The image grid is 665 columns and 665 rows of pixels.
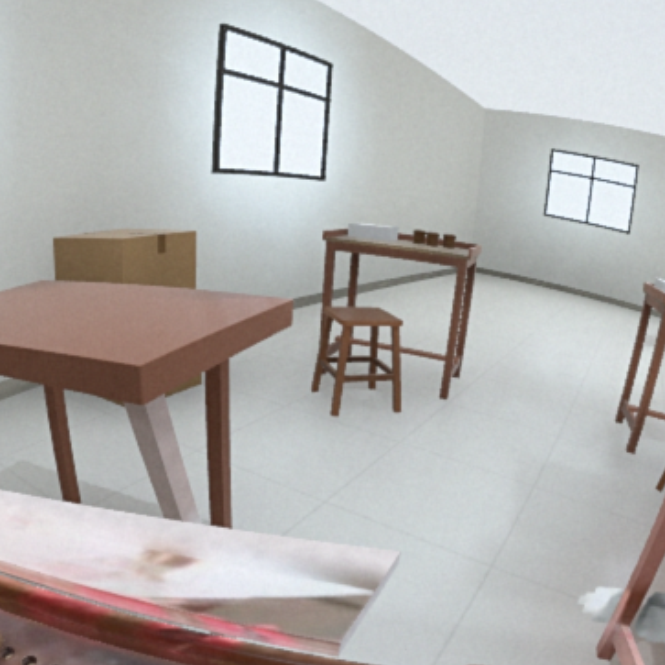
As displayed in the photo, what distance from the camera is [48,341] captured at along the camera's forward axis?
0.82m

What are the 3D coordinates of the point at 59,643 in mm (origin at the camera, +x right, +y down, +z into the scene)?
(-118, 127, 181)

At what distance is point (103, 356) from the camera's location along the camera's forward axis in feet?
2.46

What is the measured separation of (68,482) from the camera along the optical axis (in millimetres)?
1556

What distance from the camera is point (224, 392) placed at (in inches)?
50.54

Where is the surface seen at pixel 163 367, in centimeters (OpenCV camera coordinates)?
(-24.7, 4.5, 76.8)

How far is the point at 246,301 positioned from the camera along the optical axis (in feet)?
3.81

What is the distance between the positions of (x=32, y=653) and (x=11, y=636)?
0.054 ft

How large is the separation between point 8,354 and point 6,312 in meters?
0.30

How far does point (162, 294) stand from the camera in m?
1.22

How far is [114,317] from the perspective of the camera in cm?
98.4

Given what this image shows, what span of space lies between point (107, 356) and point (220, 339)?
220mm

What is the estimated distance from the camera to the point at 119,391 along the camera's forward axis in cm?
73.6

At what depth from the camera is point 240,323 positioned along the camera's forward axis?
98.4 cm

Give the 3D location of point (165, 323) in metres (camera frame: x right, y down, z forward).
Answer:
(-0.298, -0.024, 0.947)

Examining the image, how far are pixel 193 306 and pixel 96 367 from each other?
14.36 inches
